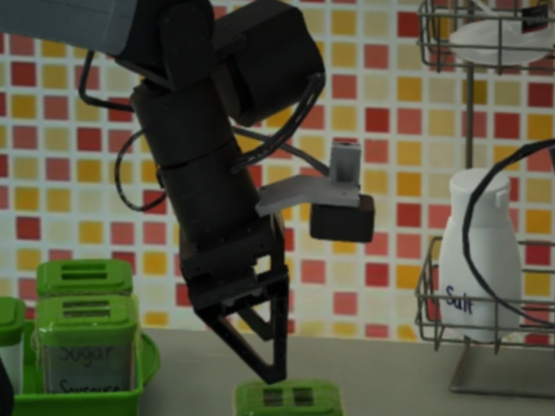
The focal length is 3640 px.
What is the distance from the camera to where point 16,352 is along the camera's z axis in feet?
8.584

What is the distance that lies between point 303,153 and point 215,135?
15.1 centimetres

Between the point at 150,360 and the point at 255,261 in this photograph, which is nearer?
the point at 255,261

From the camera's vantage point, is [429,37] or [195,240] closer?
[195,240]

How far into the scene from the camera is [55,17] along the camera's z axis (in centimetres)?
232.2

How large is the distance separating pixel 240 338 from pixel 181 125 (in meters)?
0.146

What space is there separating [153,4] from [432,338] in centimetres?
47.2

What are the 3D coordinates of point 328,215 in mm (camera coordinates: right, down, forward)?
(34, 5, 2413)

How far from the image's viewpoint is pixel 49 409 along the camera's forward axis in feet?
8.599

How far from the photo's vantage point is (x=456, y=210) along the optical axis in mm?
2676

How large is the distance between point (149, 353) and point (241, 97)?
13.53 inches

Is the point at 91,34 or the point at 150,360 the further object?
the point at 150,360

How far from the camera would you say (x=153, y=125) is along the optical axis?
2402 mm

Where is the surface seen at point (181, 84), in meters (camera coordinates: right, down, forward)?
(-0.062, -0.080, 2.370)

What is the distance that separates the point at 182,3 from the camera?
235.4cm

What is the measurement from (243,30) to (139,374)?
0.347 metres

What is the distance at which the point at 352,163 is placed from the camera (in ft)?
8.026

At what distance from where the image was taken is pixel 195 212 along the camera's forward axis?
2.416m

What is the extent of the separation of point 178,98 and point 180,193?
0.067 m

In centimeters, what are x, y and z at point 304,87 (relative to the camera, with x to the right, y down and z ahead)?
(1.8, -8.1, 243.9)

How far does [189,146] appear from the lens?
240.0 centimetres
